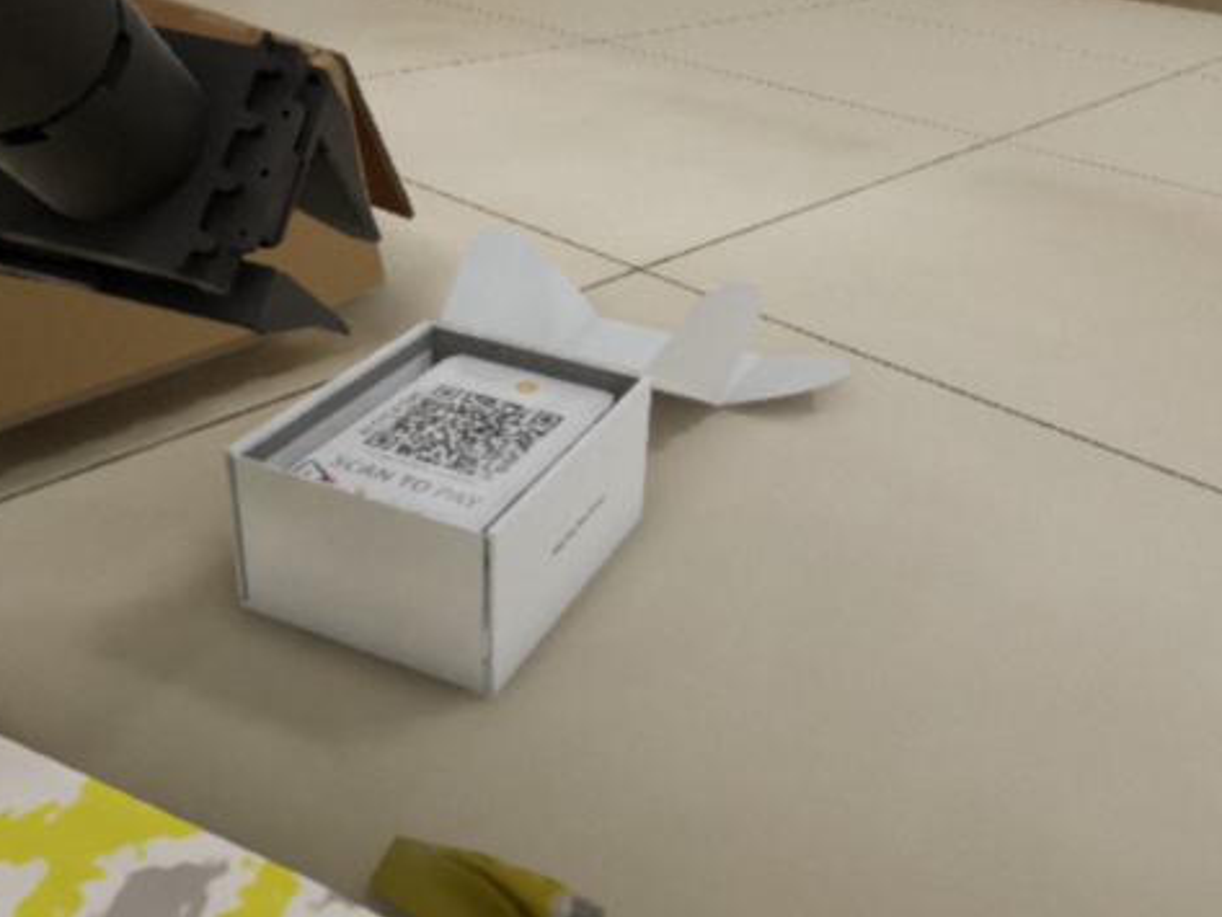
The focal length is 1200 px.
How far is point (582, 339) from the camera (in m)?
0.794
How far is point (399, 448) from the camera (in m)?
0.527
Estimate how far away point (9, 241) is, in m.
0.372
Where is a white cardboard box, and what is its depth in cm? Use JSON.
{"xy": [437, 569], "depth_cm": 47.4}
